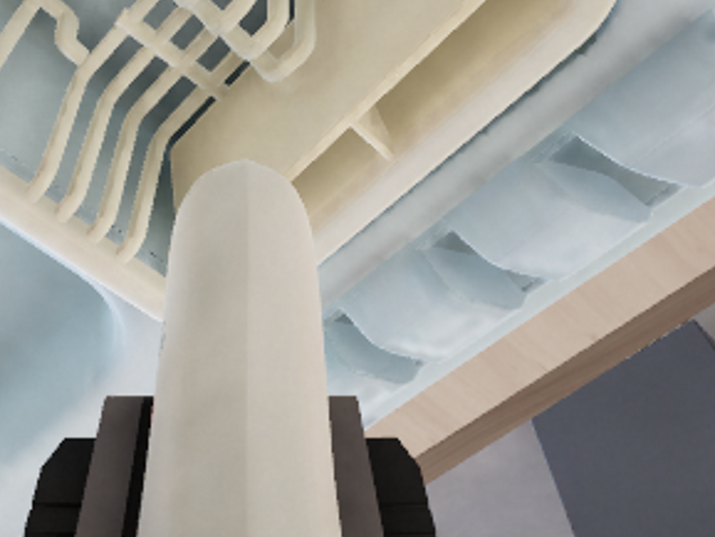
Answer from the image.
[INFO] 3D dist the yellow dish rack @ [439, 30] to the point at [33, 102]: 0.098 meters
[INFO] 3D dist the point at [248, 221] to the point at [206, 139]: 0.100 meters
[INFO] 3D dist the point at [45, 441] to the point at [639, 16]: 0.183 meters
[INFO] 3D dist the point at [77, 199] to the point at [293, 201]: 0.076 meters
